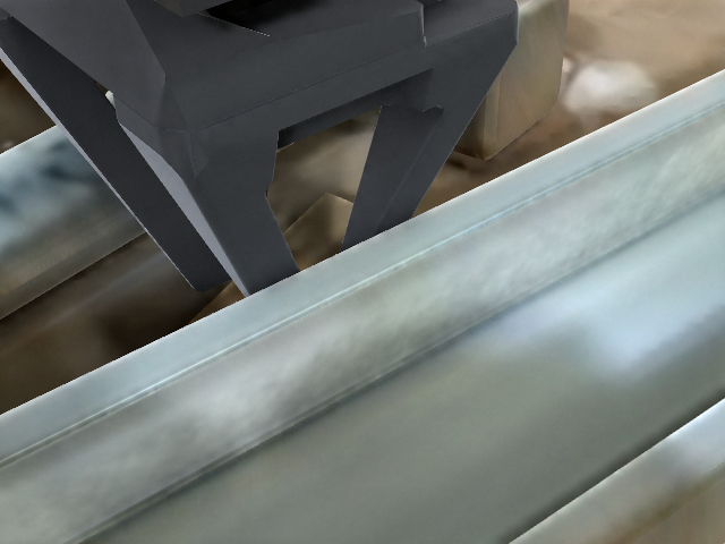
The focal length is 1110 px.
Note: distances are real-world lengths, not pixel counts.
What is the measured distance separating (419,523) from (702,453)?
0.06 m

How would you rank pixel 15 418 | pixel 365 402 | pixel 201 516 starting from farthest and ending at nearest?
1. pixel 365 402
2. pixel 201 516
3. pixel 15 418

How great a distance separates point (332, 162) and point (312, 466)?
0.325ft

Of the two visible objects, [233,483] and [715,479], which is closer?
[715,479]

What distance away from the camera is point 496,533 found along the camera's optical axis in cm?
20.4

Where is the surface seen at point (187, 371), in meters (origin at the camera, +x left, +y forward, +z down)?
(0.029, 0.181, 0.016)

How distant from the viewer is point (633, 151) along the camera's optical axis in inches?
8.93

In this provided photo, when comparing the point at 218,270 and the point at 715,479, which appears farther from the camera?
the point at 218,270

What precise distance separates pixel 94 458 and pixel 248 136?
6.7cm

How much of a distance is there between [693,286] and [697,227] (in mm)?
21

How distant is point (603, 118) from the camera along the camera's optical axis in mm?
305

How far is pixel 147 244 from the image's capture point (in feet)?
0.87

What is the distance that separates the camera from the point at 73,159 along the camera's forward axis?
0.23 meters

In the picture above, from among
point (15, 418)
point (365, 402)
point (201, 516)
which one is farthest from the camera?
point (365, 402)

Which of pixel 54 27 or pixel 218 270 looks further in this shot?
pixel 218 270

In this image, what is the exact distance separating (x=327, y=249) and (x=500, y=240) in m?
0.04

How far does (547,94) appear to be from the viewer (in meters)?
0.29

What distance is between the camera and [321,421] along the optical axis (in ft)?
0.73

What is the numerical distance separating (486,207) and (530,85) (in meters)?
0.07

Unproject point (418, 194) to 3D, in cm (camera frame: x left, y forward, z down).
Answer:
(-1.0, 20.7, -1.5)

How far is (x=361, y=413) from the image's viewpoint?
22.4cm

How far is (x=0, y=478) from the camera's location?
0.18 meters

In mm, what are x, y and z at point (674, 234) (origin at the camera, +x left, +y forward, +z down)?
(-75, 266, -9)
